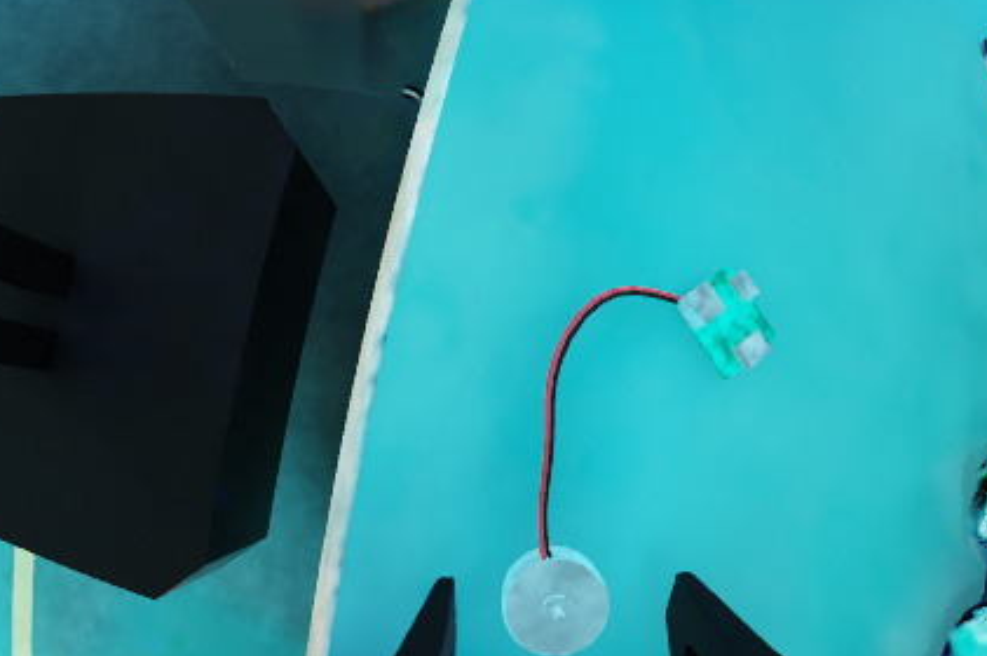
### In this image, is the silver motor near (x=559, y=589) narrower than 1 centimeter? Return a boolean.
false

